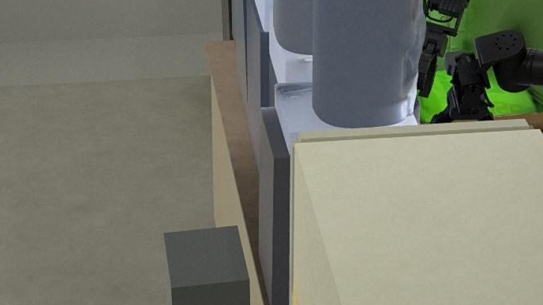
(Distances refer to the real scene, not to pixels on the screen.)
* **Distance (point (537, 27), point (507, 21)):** 0.10 meters.
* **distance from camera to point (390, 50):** 2.94 meters.
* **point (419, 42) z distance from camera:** 3.00 meters.
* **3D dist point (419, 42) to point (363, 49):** 0.14 meters.
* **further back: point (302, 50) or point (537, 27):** Point (537, 27).
